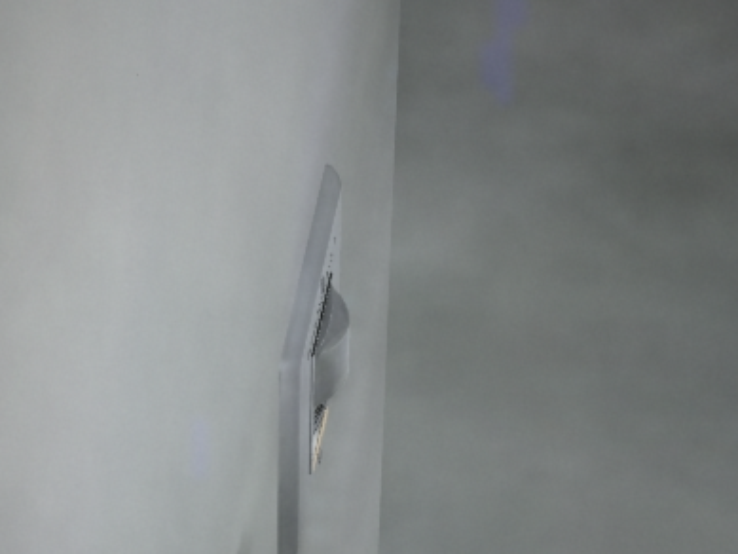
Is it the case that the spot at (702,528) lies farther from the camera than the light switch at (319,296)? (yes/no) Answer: yes
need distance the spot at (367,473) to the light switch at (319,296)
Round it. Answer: 0.4 m
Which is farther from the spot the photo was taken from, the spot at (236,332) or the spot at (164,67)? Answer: the spot at (236,332)
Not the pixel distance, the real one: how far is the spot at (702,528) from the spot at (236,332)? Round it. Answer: 0.6 m
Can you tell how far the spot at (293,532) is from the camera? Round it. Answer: 1.7 m
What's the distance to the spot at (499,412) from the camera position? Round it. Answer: 2.0 m
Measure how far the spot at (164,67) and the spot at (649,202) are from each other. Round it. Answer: 0.7 m
